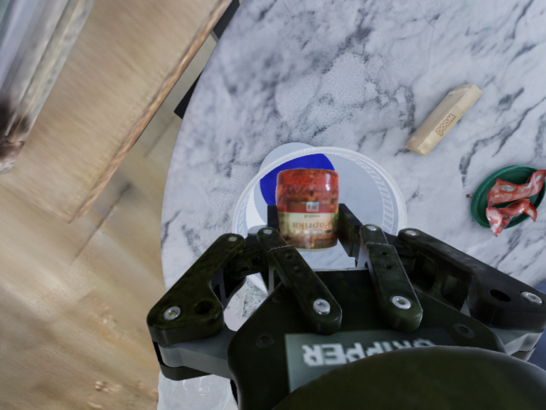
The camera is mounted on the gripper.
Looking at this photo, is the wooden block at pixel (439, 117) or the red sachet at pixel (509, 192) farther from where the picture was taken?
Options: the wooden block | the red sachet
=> the red sachet
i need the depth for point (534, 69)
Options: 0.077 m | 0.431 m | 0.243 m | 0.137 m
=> 0.243 m
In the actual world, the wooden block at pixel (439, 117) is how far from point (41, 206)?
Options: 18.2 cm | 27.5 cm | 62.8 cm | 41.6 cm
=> 41.6 cm
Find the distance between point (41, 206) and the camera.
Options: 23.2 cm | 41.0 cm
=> 23.2 cm
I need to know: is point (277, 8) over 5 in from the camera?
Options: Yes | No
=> Yes
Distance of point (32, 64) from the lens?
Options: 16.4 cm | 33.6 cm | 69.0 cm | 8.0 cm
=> 16.4 cm
